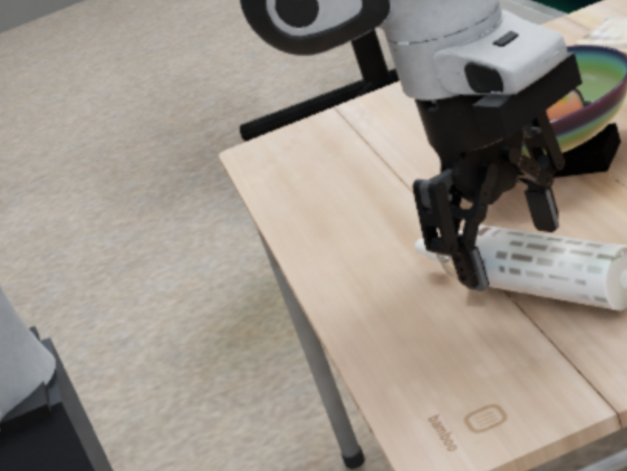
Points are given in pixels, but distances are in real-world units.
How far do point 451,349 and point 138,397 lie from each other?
3.797ft

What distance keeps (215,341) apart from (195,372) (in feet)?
0.286

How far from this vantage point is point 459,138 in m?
1.014

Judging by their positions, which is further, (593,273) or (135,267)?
(135,267)

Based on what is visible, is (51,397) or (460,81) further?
(51,397)

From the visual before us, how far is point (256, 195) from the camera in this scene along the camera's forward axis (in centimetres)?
147.1

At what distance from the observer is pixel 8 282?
2.742m

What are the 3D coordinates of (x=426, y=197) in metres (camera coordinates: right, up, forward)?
(0.085, 0.028, 1.020)

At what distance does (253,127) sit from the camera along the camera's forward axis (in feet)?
9.245

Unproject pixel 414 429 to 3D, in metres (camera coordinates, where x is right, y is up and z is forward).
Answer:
(0.072, -0.139, 0.975)

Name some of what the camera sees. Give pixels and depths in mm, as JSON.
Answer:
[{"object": "white patterned container", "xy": [581, 265], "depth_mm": 1016}]

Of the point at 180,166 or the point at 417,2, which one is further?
the point at 180,166

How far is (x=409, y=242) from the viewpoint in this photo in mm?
1248

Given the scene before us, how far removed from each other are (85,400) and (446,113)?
1313 mm

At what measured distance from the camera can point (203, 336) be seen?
225.0cm

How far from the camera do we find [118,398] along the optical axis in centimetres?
215.5

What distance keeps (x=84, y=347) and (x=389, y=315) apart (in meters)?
1.311

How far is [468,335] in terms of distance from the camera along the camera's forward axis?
1066mm
